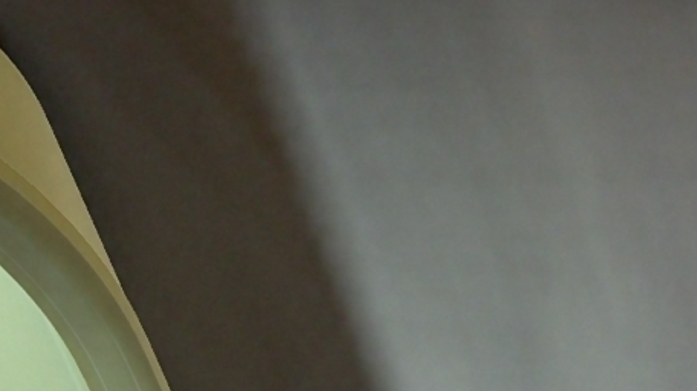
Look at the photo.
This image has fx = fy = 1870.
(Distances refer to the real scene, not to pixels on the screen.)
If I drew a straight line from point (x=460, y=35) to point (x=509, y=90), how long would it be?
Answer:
0.009 m
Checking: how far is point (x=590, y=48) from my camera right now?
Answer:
0.208 m
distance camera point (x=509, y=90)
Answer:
0.209 m
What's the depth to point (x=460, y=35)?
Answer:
0.206 m
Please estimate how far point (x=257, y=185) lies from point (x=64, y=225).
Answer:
0.069 m
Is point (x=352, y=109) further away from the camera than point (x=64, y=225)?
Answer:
yes
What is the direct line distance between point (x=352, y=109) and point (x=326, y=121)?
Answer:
0.003 m
